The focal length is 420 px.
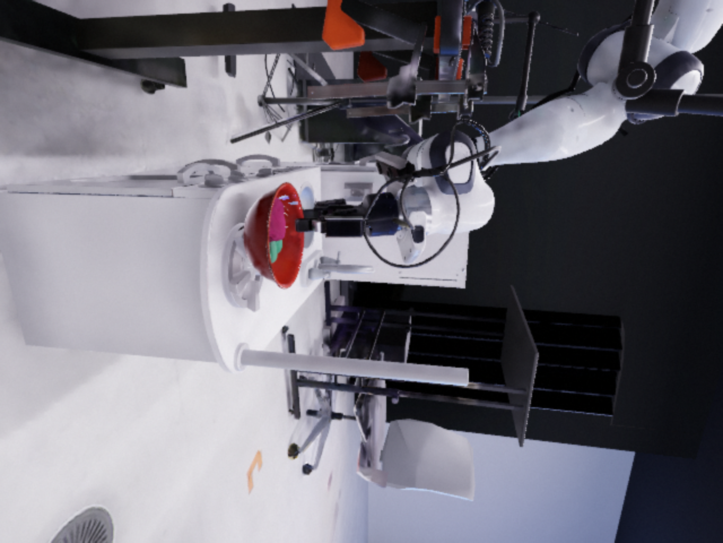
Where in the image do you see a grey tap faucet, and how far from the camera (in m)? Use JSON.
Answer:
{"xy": [334, 267], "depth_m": 1.011}

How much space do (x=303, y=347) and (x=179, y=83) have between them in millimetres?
1692

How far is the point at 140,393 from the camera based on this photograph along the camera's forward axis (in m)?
1.100

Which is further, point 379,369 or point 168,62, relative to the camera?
point 168,62

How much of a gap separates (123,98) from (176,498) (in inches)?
44.46

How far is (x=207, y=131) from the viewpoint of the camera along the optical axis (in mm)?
1340

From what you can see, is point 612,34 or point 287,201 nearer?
point 287,201

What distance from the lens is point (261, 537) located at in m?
1.992

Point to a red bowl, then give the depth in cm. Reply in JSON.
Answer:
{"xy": [259, 225], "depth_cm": 57.2}

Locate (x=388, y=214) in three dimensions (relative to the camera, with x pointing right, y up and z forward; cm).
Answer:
(4.4, 9.4, 70.2)

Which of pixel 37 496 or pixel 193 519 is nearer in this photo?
pixel 37 496

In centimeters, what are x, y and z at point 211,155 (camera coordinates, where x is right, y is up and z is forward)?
(-48.5, 37.5, 137.4)

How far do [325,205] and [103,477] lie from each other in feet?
2.748

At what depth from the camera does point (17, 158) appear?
746 mm

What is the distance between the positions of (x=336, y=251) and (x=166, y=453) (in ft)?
2.508

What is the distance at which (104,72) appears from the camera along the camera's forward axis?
925 mm

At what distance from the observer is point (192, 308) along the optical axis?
0.692m

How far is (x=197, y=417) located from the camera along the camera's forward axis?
1.376 m

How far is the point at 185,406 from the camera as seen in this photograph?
4.292 ft
